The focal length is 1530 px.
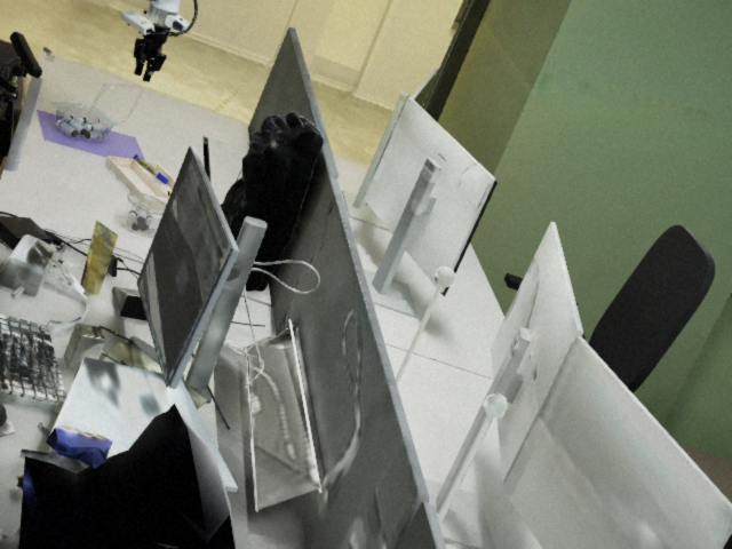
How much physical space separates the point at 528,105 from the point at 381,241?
1.107 metres

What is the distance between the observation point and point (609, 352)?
5101mm

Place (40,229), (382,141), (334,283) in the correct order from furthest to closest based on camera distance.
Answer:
(382,141), (40,229), (334,283)

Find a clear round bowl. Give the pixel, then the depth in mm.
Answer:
[144,221], 4168 mm

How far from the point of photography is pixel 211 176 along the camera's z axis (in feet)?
15.961

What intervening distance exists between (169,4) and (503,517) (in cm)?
188.4

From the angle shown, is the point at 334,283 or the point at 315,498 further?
the point at 334,283

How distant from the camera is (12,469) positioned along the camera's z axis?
113.37 inches

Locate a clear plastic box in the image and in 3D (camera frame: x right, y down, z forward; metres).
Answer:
(106, 114), at (-0.785, -0.484, 4.645)

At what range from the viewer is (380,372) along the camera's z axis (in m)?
2.948

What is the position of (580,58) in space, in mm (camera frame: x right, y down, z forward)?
(798, -802, 5700)

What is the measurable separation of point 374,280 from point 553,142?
1.551 m

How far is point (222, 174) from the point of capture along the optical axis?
4929 mm

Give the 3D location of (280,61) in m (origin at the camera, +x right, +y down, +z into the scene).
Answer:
(-0.295, -0.739, 5.309)

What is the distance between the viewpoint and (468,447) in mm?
3324

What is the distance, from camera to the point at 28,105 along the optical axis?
189.25 inches

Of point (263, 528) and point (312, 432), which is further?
point (312, 432)

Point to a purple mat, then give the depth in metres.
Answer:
(130,148), 4.798 metres

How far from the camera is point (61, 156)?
14.742 feet

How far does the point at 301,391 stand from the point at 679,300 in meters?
1.836

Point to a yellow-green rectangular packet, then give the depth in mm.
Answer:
(90, 284), 3714 mm
